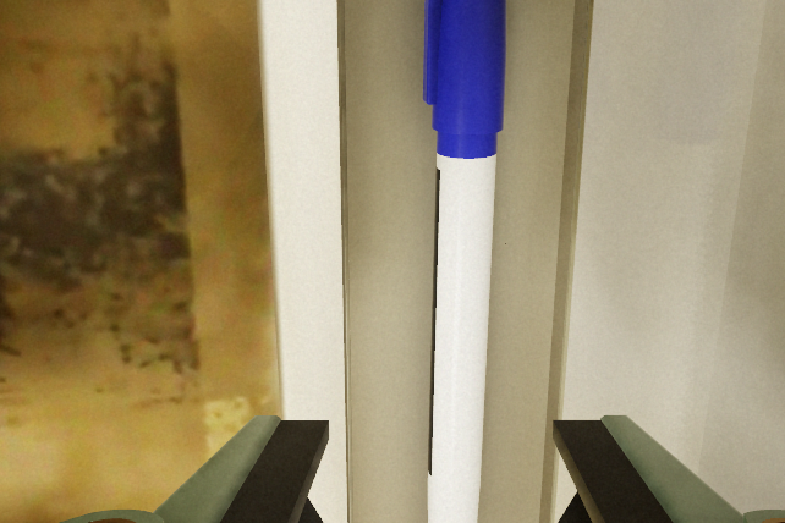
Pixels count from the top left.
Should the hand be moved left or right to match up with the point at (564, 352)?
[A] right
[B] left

[A] right

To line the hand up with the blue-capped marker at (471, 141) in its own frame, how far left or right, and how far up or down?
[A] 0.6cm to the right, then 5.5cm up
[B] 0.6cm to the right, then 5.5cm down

[A] 0.6cm to the right, then 5.5cm up

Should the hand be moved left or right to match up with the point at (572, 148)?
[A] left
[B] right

[B] right

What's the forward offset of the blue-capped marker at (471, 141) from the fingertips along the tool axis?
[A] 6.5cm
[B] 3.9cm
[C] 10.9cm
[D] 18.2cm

[B] 3.9cm

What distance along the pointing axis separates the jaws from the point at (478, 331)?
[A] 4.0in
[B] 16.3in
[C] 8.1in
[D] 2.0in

[D] 2.0in

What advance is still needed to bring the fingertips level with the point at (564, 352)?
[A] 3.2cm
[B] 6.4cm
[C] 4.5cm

[B] 6.4cm

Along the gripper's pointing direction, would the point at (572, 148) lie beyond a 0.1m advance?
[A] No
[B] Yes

[A] No

